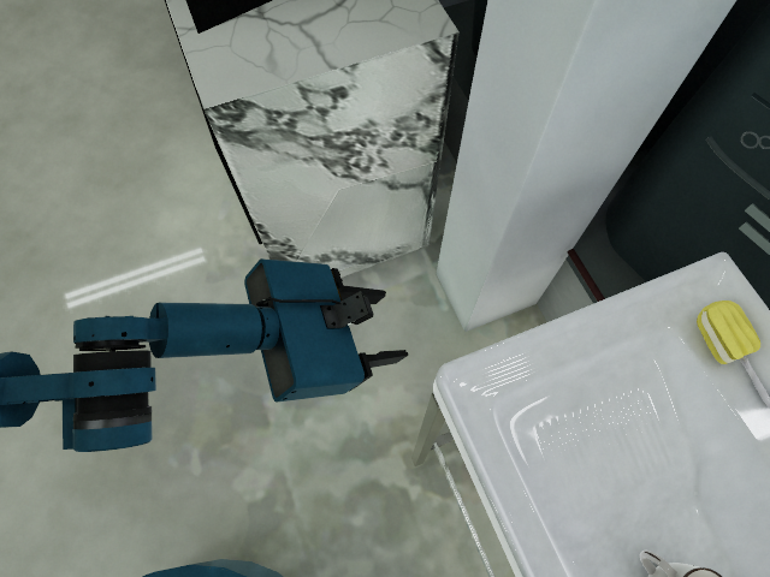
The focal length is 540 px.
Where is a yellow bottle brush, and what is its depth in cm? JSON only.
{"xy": [721, 332], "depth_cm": 70.3}
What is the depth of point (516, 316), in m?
1.590
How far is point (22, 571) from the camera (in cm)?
132.2
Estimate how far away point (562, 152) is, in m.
0.854
